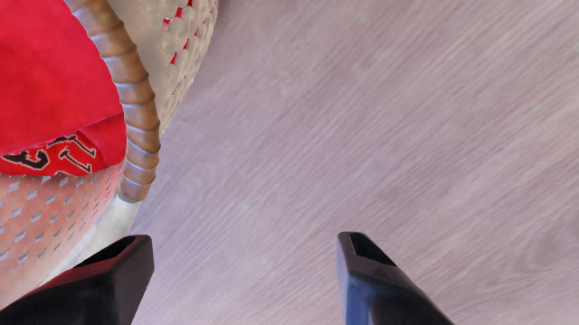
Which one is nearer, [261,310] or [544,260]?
[544,260]

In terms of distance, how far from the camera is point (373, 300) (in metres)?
0.084

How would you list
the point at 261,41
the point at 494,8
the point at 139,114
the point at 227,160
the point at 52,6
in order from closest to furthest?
the point at 139,114, the point at 52,6, the point at 494,8, the point at 261,41, the point at 227,160

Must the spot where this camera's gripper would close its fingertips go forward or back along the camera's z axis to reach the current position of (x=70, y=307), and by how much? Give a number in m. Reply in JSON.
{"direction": "back", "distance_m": 0.032}

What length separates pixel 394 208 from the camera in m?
0.344

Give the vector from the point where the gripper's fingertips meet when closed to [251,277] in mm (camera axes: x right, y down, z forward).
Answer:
(-18, 65, 292)

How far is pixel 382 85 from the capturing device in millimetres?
301

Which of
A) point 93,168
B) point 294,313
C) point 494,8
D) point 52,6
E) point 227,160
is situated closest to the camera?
point 52,6

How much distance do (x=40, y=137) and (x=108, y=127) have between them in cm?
3.7

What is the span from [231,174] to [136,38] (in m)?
0.190

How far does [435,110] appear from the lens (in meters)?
0.302

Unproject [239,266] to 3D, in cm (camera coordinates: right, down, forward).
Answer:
(-3.8, 7.9, 40.2)

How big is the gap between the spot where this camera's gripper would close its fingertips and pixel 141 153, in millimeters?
68

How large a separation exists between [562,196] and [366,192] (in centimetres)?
11.5

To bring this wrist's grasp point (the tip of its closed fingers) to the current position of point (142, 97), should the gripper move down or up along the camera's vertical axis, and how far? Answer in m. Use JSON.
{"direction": "up", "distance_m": 0.042}

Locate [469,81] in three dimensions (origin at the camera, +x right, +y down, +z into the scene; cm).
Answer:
(9.8, -4.4, 28.9)

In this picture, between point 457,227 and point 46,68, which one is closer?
point 46,68

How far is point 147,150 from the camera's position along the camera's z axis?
165 millimetres

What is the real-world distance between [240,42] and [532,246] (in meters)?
0.223

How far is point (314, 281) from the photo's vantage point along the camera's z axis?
0.394 metres

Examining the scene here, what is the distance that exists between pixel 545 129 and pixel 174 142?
22.6 cm

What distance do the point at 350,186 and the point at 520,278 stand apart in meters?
0.131

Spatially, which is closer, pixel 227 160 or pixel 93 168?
pixel 93 168

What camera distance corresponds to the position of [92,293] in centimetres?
8.6

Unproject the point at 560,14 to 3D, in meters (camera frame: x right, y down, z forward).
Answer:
(0.134, -0.073, 0.262)

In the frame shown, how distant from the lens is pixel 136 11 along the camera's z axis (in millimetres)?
178

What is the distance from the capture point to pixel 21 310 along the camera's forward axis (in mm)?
77
